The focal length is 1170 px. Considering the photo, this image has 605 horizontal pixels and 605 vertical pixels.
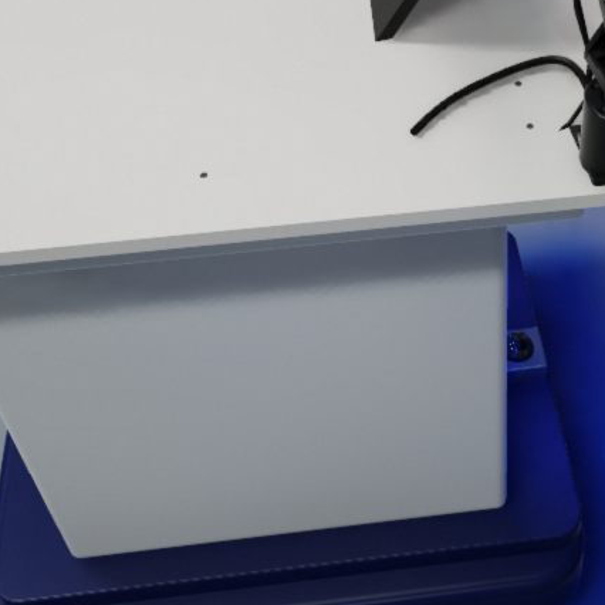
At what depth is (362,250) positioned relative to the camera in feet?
3.26

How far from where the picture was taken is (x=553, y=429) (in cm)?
137.9

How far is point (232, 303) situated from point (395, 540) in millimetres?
414

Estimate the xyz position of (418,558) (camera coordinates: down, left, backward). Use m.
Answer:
(0.282, -0.128, -1.303)

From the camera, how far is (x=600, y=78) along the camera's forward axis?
75.6cm

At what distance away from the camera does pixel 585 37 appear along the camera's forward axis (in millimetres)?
783

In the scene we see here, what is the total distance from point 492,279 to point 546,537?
1.293ft

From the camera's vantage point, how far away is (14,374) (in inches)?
43.09

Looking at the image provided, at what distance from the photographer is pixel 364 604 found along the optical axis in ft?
4.27

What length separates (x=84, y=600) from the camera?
52.23 inches

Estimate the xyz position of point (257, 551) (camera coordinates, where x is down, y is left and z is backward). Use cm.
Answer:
(27.6, 4.8, -132.4)

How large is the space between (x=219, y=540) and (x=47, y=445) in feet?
0.82

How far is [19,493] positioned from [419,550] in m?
0.48

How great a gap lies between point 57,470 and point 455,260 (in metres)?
0.47

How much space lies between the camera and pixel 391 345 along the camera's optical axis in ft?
3.58

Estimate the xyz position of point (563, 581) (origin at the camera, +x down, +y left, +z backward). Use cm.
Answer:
(30.8, -28.8, -129.7)

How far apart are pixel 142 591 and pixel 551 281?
767 mm

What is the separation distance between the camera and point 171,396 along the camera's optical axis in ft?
3.71
